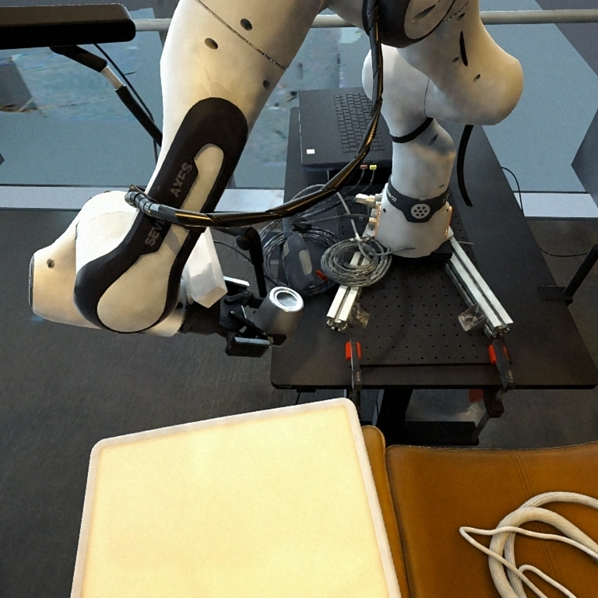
### So how far away from us is the thick white rope near (x=517, y=515) in this picture?
1. 65.7 centimeters
2. 119.5 centimeters
3. 36.1 centimeters
1. 65.7 centimeters

### From the camera's point of view, is the surface at (x=377, y=6) more than 20 centimeters away?
1. Yes
2. No
1. Yes

### Give me the depth of the thin white cord near (x=527, y=532).
1. 110.6 centimeters
2. 64.2 centimeters
2. 64.2 centimeters

